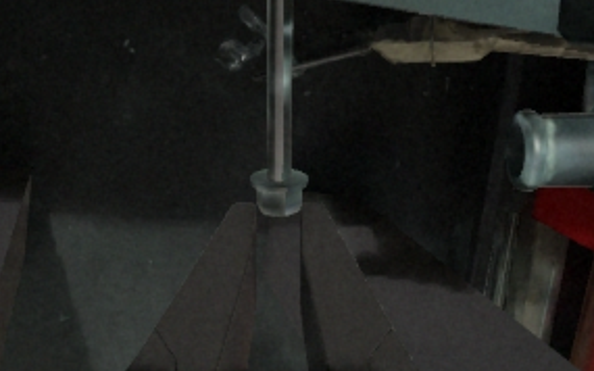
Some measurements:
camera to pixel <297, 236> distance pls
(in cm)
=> approx. 102.9 cm
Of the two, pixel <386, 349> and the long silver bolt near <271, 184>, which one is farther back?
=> the long silver bolt near <271, 184>
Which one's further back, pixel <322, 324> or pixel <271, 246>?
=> pixel <271, 246>
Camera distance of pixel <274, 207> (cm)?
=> approx. 13.2 cm
